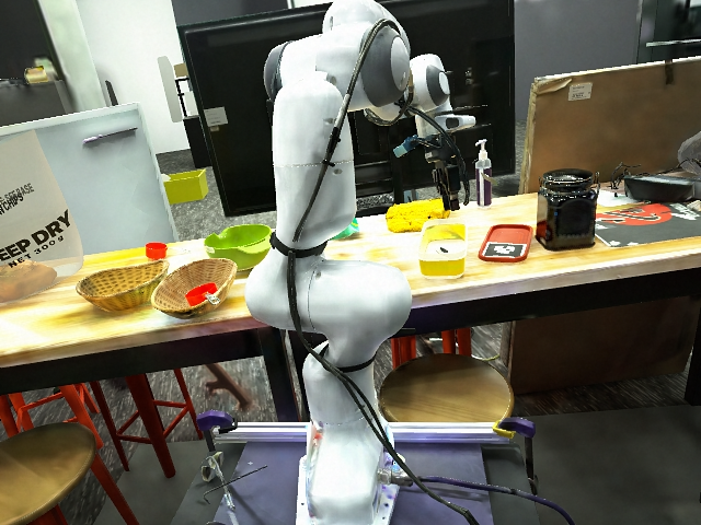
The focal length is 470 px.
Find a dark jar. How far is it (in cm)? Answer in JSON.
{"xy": [575, 229], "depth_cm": 112.2}
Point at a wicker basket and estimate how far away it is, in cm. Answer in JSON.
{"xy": [103, 287], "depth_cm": 123.1}
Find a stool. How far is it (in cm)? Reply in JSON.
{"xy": [141, 391], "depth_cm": 175.3}
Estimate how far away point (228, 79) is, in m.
2.160
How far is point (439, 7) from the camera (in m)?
2.105
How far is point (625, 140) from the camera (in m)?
1.521
